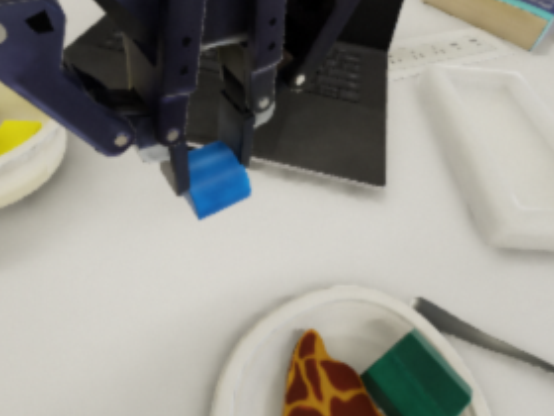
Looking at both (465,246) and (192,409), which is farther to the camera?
(465,246)

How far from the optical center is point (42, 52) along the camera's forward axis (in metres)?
0.083

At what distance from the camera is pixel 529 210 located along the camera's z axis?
28.4 centimetres

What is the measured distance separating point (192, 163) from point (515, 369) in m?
0.236

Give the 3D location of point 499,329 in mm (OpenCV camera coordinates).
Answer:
(149, 81, 252)

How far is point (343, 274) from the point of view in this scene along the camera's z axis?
10.30 inches

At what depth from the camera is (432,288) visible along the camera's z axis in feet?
0.867

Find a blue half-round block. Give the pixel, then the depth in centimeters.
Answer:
(210,167), 17.2 centimeters

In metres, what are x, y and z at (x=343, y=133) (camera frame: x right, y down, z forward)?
(0.061, -0.070, 0.334)

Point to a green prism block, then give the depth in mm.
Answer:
(400, 385), 189 mm

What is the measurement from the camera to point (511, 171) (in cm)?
34.1

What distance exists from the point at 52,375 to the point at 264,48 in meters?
0.206

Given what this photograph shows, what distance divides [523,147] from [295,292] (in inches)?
11.10

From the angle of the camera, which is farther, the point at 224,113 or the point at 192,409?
the point at 192,409

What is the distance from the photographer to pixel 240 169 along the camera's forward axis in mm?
178

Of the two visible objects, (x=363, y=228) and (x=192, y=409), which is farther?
(x=363, y=228)

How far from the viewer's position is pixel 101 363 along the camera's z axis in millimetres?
207

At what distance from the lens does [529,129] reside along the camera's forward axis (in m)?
0.368

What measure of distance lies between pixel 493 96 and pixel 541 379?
0.303m
